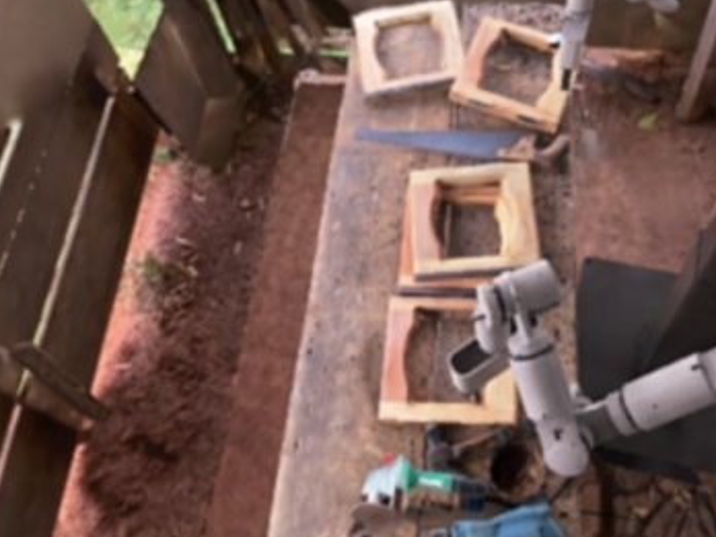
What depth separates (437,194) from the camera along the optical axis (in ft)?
5.738

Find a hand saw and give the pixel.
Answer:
(426, 140)

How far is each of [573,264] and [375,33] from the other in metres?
0.878

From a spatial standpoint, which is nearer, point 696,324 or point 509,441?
point 509,441

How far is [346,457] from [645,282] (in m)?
1.108

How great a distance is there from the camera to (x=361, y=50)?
2.039 m

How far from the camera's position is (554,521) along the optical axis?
1364mm

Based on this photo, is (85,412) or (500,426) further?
(85,412)

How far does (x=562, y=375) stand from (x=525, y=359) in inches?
2.39

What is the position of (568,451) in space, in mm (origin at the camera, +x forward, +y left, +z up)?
(1056, -312, -270)

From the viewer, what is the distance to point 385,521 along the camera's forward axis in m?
1.438

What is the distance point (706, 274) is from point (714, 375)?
0.535 meters

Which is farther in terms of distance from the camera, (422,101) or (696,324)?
(422,101)

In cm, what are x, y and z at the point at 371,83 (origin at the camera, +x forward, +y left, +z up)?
(197.7, -3.8, 49.5)

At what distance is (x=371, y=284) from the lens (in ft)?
5.646

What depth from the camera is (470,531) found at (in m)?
1.381

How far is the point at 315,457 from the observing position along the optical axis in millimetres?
1547

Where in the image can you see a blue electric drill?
(509, 531)

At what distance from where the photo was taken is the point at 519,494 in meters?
1.437
